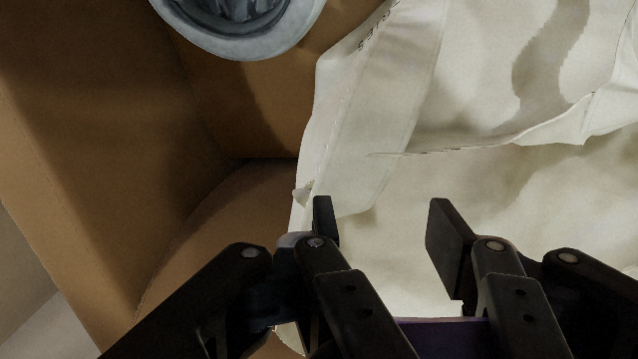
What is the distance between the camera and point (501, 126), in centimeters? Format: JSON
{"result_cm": 23.8}
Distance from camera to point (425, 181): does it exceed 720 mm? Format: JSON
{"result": false}
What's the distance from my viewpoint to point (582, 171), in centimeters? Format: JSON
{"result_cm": 34.7}
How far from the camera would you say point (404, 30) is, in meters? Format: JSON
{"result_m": 0.231}
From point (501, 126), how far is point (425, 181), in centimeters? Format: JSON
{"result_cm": 24.7}
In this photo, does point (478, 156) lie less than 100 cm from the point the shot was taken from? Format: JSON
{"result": true}
